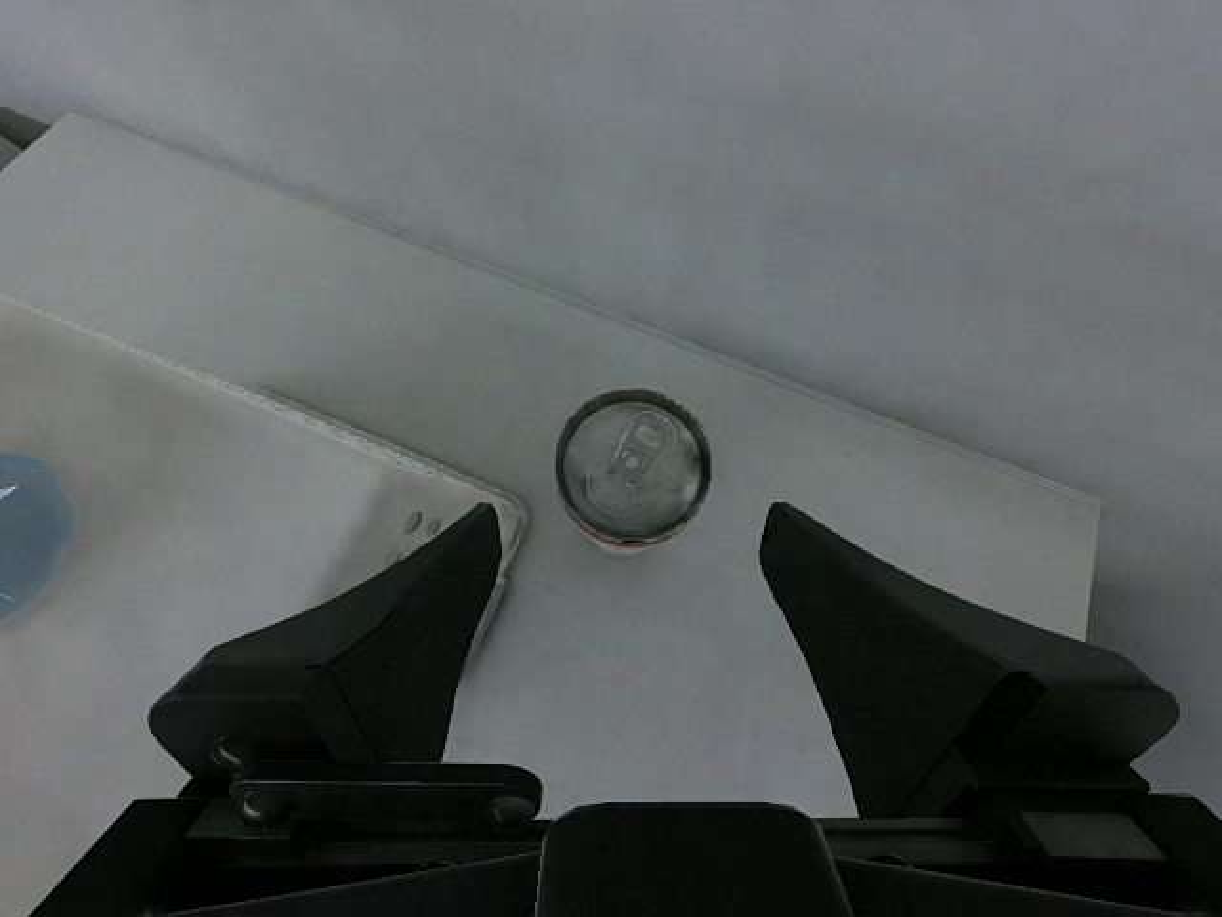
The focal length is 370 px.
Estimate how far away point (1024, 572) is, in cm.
25.6
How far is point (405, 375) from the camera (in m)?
0.30
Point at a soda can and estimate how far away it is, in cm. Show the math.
Location: (608, 470)
Edges: (575, 525), (689, 410)
Span in pixels = √((689 − 575)² + (525 − 410)²) = 162 px
Actual span ≈ 5.7 cm
Distance from the camera = focal length × actual span / span in pixels = 370 × 5.7 / 162 = 13.0 cm
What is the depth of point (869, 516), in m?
0.27
